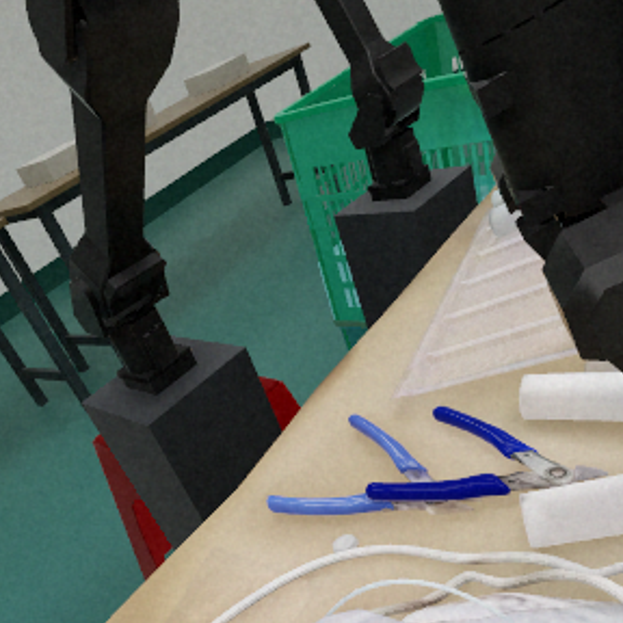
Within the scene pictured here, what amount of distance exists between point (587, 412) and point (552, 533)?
0.106 metres

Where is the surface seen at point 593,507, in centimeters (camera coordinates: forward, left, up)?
(31.7, -14.1, -10.1)

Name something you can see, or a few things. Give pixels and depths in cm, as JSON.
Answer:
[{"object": "blue handled pliers", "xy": [552, 479], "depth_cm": 36.4}, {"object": "white cord", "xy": [561, 572], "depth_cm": 30.1}]

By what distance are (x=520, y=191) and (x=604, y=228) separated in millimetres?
58

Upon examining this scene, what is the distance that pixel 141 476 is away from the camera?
0.708 metres

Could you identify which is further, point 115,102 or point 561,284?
point 115,102

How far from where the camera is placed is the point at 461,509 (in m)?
0.369

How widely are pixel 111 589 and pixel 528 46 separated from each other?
5.237 ft

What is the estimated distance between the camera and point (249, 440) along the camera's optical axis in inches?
27.48

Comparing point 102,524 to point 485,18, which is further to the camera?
point 102,524

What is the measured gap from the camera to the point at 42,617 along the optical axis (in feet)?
4.843

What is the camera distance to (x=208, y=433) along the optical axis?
0.657m

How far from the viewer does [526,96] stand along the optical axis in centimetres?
23.7

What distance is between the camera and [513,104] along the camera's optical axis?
24.1 centimetres

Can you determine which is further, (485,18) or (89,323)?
(89,323)

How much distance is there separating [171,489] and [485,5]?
0.558 metres

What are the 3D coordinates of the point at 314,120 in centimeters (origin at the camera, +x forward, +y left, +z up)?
(133.0, 0.1, 33.4)

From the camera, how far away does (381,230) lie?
3.065ft
